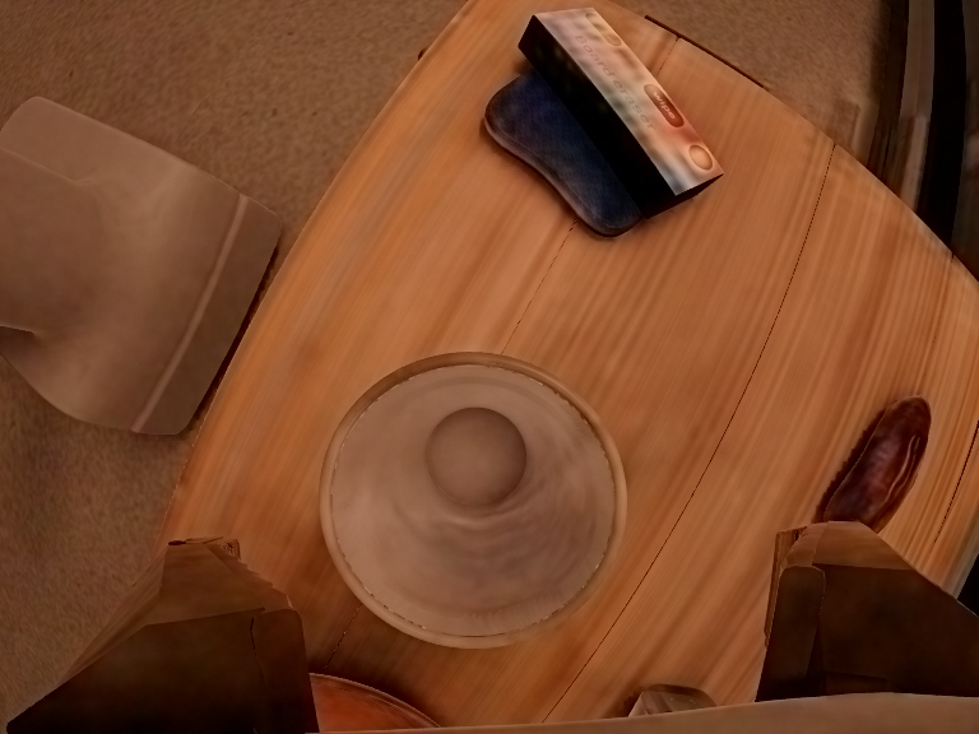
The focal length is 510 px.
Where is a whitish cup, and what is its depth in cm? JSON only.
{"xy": [427, 528], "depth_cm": 23.6}
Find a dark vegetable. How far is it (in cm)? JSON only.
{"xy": [895, 431], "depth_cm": 26.5}
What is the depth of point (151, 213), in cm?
47.8
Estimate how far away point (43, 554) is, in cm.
71.6
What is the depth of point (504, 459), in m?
0.288
